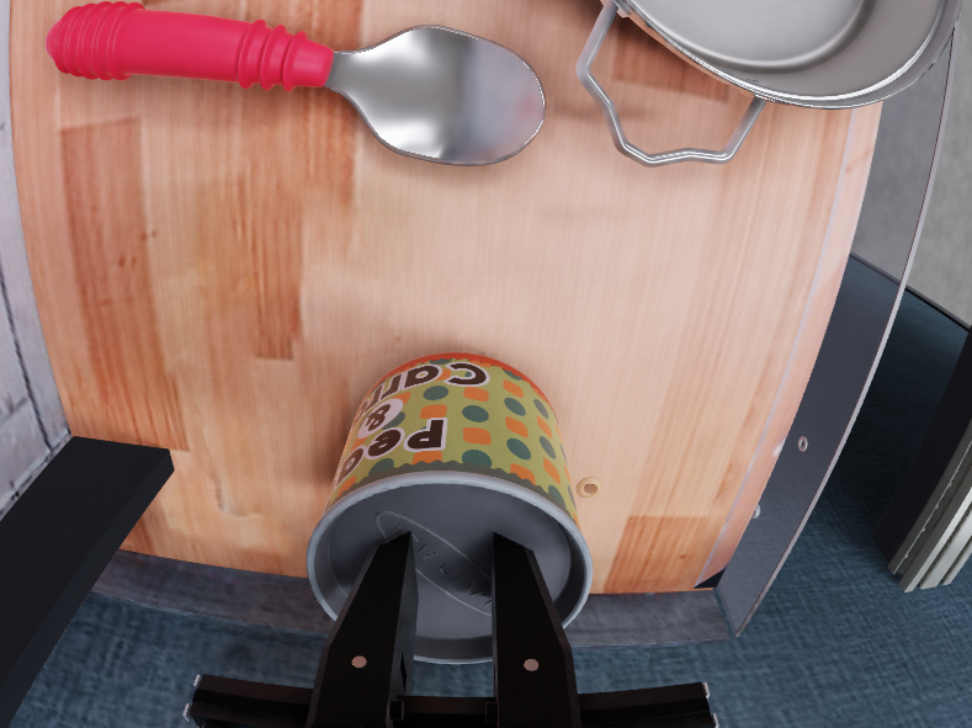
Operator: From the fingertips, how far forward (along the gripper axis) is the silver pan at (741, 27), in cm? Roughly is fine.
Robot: 5
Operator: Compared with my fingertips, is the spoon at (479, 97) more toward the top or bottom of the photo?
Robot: Top.
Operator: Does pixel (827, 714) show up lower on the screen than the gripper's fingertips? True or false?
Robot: True.
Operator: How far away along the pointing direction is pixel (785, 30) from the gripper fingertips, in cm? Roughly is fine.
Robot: 5
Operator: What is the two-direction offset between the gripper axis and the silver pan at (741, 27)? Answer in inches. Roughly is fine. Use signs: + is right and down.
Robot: [+3, -5]
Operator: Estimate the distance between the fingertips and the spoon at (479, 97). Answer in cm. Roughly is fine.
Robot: 11
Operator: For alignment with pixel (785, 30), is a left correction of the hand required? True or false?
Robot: False.
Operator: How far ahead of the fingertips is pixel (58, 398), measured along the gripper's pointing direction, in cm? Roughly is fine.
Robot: 5
